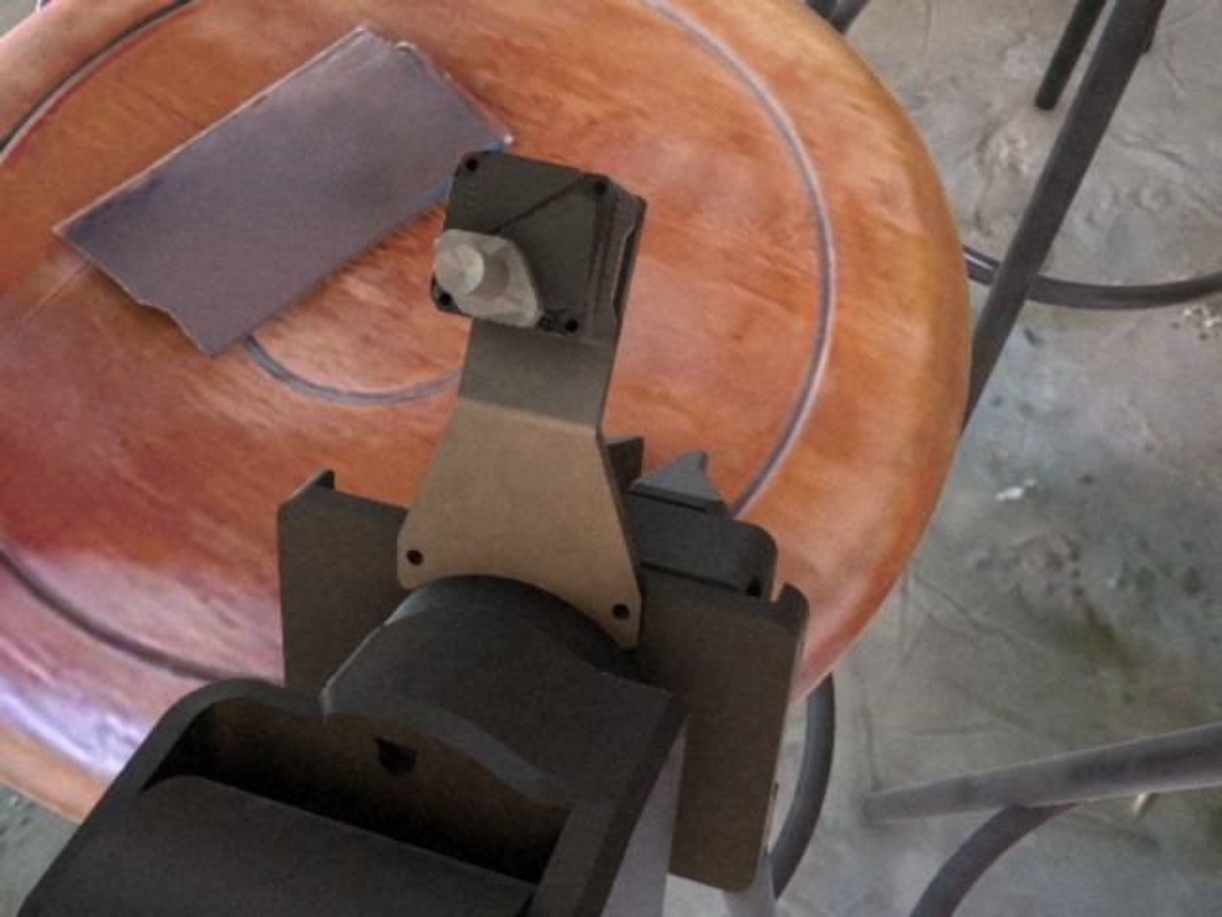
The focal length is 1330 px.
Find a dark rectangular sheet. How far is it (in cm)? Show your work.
Position in the image: (231, 253)
Edges: (129, 295), (450, 75)
Size in the image = √((450 − 129)² + (295 − 75)²) = 389 px
True size ≈ 11.7 cm
Distance = focal length × true size ÷ size in the image = 1330 × 11.7 ÷ 389 = 40.0 cm
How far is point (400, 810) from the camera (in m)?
0.205
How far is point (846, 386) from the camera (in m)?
0.354
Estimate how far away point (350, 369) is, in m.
0.368
